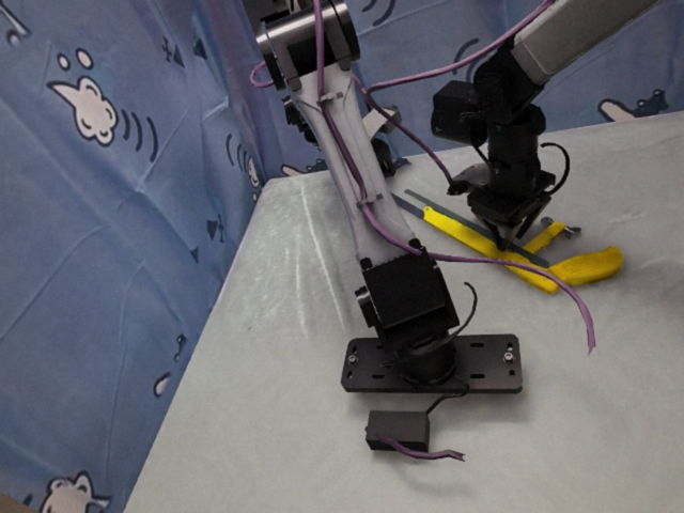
1. is the camera less than 23 centimetres away from pixel (x=606, y=18)
No.
2. Tell me the distance from the camera to pixel (x=559, y=53).
44.6 centimetres.
3. Calculate the distance from the grey metal saw blade @ (x=428, y=201) to pixel (x=389, y=232).
38.3 centimetres.
4. does the grey metal saw blade @ (x=428, y=201) sit closer to the lens than pixel (x=497, y=77) does
No.
